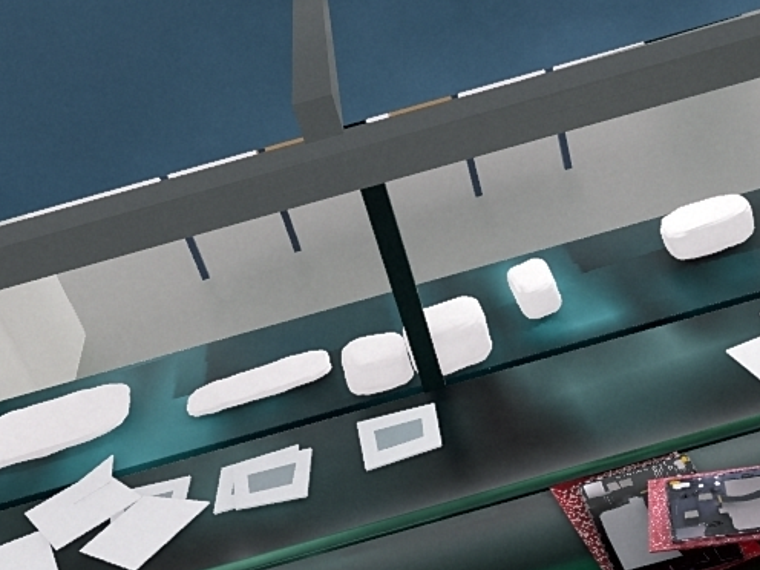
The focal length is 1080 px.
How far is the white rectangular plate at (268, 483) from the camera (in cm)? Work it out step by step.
Real span ≈ 12.8 cm
Edge pixels: (234, 486), (309, 472)
Span in pixels = √((309 − 234)² + (486 − 472)²) = 76 px
Depth = focal length × real span ÷ span in pixels = 1080 × 12.8 ÷ 76 = 181.9 cm
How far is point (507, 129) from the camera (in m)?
0.78
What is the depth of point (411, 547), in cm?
157.3
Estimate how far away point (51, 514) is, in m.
1.85
